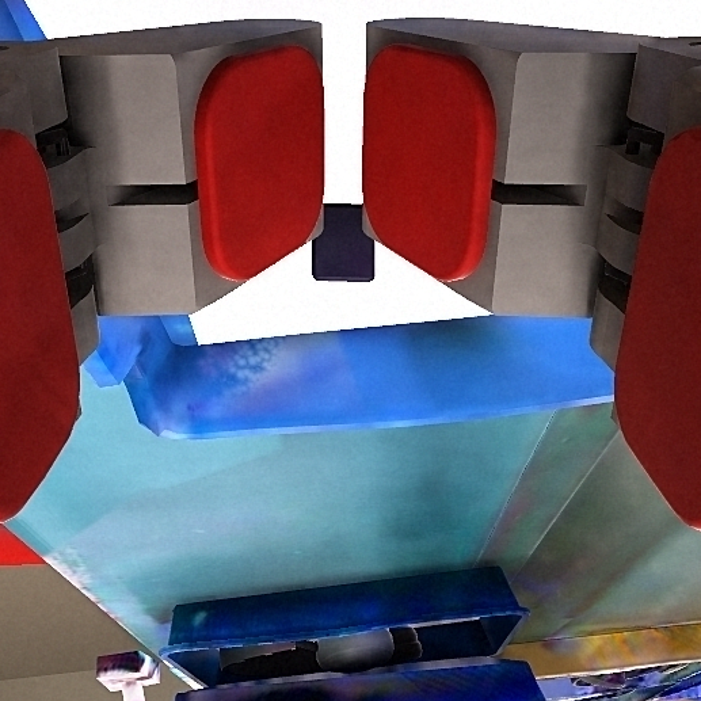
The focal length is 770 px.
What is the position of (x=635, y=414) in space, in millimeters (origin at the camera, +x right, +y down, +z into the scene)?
(27, 6, 73)

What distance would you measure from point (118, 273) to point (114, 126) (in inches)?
0.76

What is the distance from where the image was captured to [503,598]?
2.060 ft

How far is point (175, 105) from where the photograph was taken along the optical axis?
90 millimetres

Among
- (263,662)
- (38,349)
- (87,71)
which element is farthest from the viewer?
(263,662)

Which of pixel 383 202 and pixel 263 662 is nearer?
pixel 383 202

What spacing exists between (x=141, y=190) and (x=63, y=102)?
0.018m

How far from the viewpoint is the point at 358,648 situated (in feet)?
2.146

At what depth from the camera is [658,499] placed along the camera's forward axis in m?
0.554

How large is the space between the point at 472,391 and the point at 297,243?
18.2 centimetres

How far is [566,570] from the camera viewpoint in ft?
2.311

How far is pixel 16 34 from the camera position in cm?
17.0

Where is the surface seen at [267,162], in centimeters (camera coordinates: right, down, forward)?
(-1.2, -2.7, 10.6)

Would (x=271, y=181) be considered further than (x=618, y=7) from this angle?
No

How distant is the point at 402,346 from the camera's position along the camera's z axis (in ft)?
0.973

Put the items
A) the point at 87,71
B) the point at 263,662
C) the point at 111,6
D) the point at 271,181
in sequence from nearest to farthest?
the point at 87,71 → the point at 271,181 → the point at 111,6 → the point at 263,662

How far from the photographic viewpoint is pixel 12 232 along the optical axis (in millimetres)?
61

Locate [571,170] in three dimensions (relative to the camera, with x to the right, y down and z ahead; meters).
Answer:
(0.027, -0.022, 0.095)

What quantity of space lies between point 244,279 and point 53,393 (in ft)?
0.140

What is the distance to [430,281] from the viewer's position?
275 mm

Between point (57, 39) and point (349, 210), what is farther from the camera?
point (349, 210)

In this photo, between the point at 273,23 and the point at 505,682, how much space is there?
60.2 centimetres

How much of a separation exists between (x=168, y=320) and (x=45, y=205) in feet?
0.717
